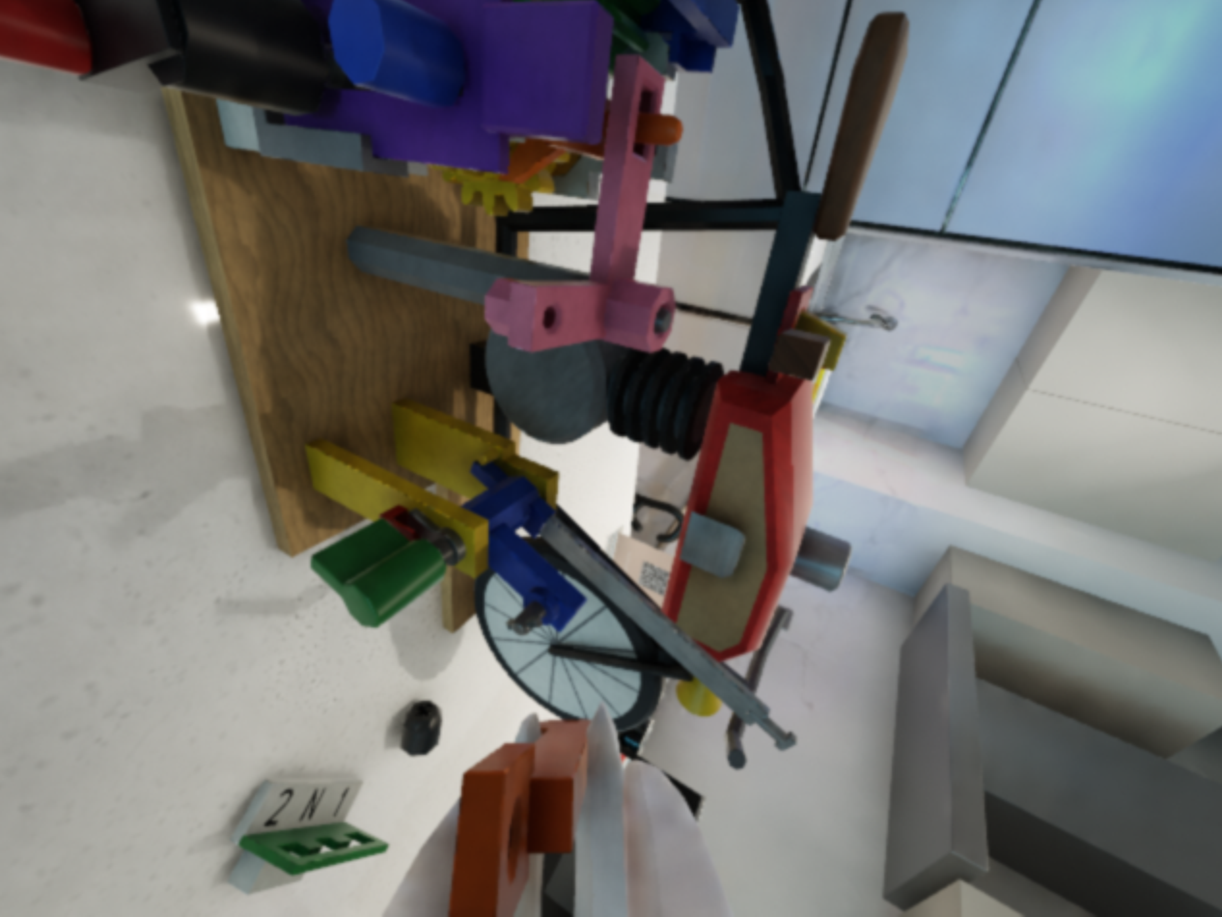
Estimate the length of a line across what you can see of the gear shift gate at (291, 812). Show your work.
Physical span ≈ 5.5 cm
Endpoints: (280, 778), (310, 870)
Apparent span = sqrt((310 - 280)^2 + (870 - 778)^2) = 97 px
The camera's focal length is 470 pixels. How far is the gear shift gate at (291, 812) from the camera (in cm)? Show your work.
Distance from the camera = focal length * physical span / apparent span = 470 * 5.5 / 97 = 26.6 cm
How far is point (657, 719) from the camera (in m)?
1.587
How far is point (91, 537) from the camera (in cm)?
18.0
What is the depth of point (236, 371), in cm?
20.1
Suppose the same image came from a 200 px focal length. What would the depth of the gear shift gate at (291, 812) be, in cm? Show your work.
Distance from the camera = focal length * physical span / apparent span = 200 * 5.5 / 97 = 11.3 cm
